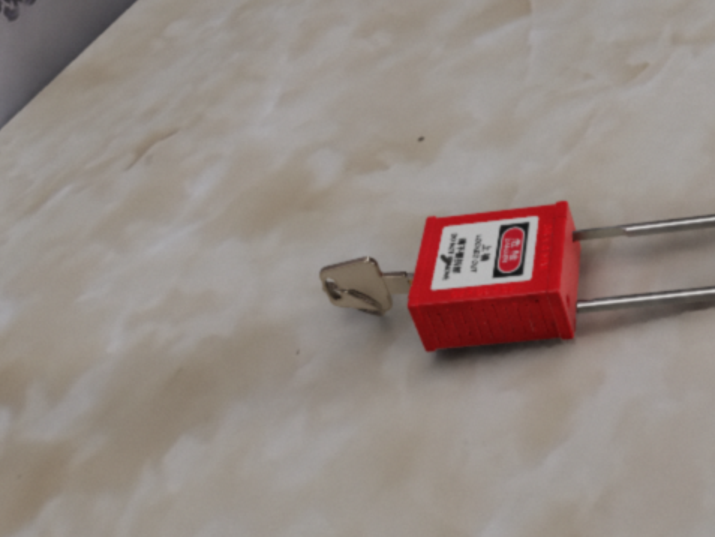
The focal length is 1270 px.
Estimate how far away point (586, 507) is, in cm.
31.8
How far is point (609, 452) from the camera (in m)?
0.33
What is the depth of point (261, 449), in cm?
37.7
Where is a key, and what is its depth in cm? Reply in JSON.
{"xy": [375, 290], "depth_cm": 38.8}
